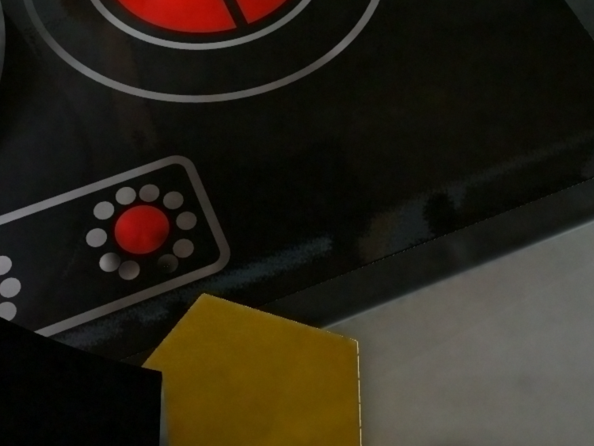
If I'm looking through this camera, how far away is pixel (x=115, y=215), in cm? 16.6
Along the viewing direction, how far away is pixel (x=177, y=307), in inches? 6.2
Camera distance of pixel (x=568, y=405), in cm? 15.1
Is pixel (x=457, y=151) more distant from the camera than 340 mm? nope
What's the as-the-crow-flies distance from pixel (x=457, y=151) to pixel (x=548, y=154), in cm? 2.0
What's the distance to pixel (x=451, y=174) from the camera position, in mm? 170
